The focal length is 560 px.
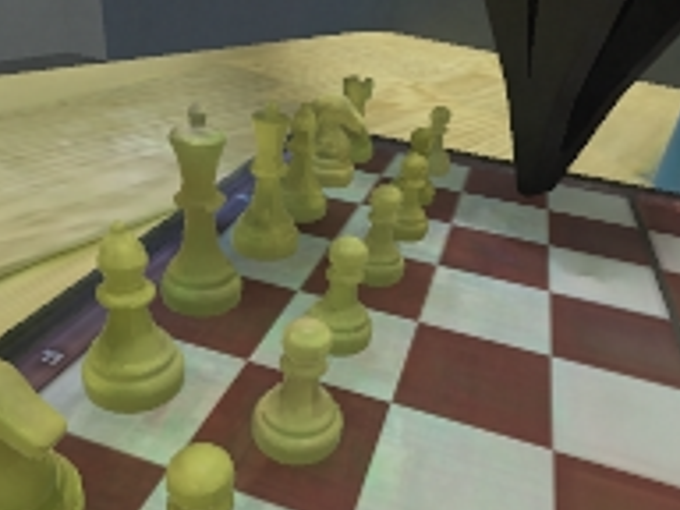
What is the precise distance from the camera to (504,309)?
0.394 feet

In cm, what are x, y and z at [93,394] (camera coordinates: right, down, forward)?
(-3.7, 2.1, 7.9)

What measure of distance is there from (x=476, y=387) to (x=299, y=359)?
39 millimetres

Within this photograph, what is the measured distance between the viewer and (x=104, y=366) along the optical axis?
0.078m

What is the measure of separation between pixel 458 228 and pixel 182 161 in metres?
0.083

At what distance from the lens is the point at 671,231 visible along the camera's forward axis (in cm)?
16.9

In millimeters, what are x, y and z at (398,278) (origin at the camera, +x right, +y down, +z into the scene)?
(12, 7, 124)

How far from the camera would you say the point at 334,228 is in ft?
0.477

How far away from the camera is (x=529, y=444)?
8.5 cm

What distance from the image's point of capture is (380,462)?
7.8 cm

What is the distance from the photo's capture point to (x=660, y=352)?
0.370 ft

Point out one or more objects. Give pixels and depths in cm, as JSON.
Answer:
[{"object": "light king", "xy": [196, 263], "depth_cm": 10.2}, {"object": "light bishop", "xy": [129, 355], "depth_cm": 7.9}]

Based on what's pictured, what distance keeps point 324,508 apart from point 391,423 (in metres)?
0.020

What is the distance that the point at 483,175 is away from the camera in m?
0.195

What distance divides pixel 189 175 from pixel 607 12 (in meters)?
0.102
